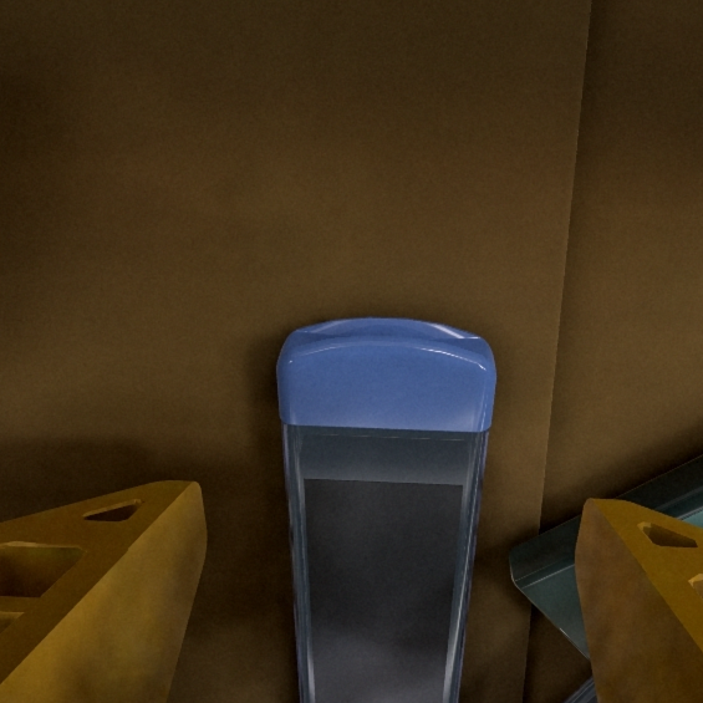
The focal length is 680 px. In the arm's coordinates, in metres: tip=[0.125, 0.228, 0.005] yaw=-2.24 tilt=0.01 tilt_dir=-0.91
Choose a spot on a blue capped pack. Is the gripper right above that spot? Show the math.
Blue capped pack: at (356, 623)
Where the gripper would land: (389, 481)
Offset right in the image ≈ -0.005 m
Offset up in the image ≈ -0.034 m
Image right, in the arm's axes = (cos(yaw), sin(yaw)) = (cos(-2.24), sin(-2.24)) = (-0.620, -0.784)
Image up, in the arm's axes = (-sin(yaw), cos(yaw)) = (0.784, -0.620)
Move = offset right · image right + offset up · image up = -0.005 · (-0.620, -0.784) + (-0.034) · (0.784, -0.620) = (-0.024, 0.025) m
Goal = tip + move = (0.125, 0.228) + (-0.024, 0.025) = (0.101, 0.253) m
Distance to move = √((-0.024)² + 0.025²) = 0.035 m
Lined up (within 0.02 m)? 0.035 ≥ 0.02, so no
